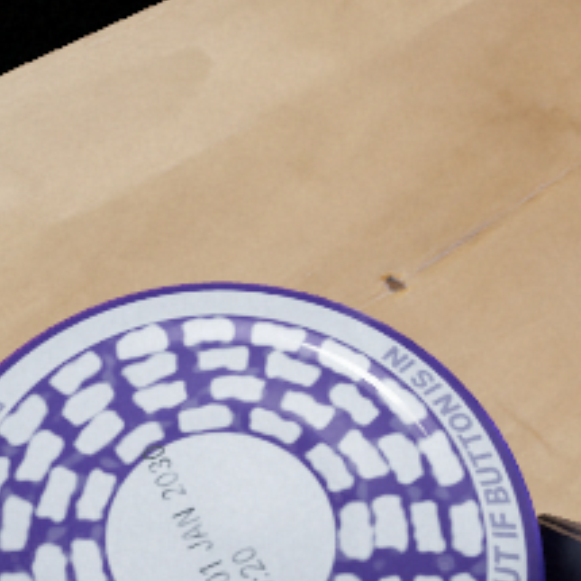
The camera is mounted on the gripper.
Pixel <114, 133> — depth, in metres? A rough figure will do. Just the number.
0.36
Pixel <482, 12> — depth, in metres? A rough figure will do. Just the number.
0.41
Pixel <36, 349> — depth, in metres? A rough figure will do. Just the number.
0.13
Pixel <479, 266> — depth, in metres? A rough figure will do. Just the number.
0.33
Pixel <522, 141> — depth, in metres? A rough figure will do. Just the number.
0.36
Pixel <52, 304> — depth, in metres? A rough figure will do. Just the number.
0.31
